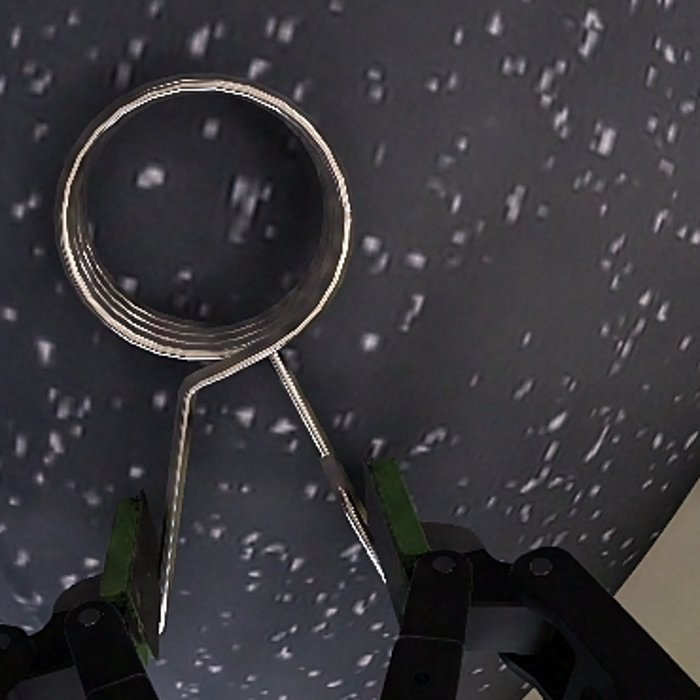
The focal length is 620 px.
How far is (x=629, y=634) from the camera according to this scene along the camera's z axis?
9.4 cm

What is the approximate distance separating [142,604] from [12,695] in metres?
0.036

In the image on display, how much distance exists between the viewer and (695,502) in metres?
0.190

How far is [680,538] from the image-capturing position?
0.190 meters

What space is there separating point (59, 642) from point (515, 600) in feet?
0.297

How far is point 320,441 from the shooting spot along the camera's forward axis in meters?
0.154

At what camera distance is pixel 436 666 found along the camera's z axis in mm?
90

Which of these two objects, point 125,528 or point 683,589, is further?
point 683,589

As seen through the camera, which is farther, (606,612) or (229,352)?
(229,352)

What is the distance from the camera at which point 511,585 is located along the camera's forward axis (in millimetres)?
113

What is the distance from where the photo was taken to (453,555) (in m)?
0.119

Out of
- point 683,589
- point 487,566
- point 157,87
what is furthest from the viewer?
point 683,589

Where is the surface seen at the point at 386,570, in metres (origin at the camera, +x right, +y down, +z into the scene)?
(0.010, 0.052, 0.141)

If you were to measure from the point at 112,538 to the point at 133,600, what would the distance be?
1.9cm

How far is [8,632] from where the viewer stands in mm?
100

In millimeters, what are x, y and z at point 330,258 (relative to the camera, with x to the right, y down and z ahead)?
(-4, -18, 119)

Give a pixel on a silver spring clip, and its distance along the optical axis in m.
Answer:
(271, 337), 0.122 m

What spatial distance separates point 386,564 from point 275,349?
0.193ft
